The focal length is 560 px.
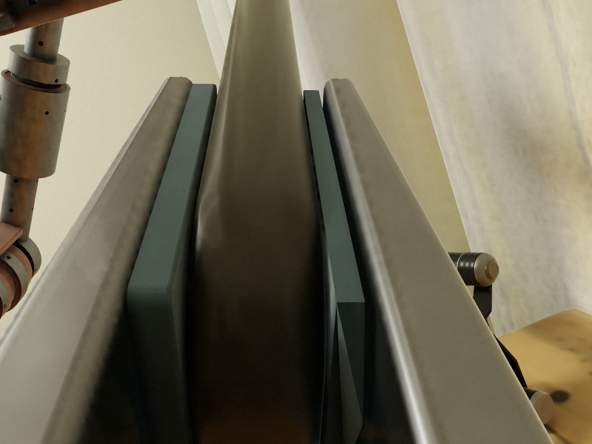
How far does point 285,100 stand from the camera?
6.6 centimetres

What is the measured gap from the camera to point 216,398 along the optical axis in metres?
0.04

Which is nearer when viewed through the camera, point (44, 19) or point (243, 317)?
point (243, 317)

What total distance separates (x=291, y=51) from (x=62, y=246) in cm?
5.4

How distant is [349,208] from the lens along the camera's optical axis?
0.05 metres

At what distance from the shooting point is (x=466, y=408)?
0.03m

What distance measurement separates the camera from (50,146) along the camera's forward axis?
21.20 inches

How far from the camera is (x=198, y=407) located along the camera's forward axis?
0.04 meters

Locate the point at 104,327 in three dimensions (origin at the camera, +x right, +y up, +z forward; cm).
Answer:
(-1.2, -0.7, 3.5)

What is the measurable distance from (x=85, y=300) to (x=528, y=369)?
1.577 ft

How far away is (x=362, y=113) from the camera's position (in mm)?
64

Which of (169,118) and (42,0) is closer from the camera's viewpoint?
(169,118)

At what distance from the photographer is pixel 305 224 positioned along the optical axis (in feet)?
0.15

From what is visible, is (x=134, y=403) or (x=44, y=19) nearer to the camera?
(x=134, y=403)

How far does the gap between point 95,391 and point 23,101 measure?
0.54m

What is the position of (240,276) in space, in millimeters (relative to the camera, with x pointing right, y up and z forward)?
(-4, -4, 44)

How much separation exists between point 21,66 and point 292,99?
506mm
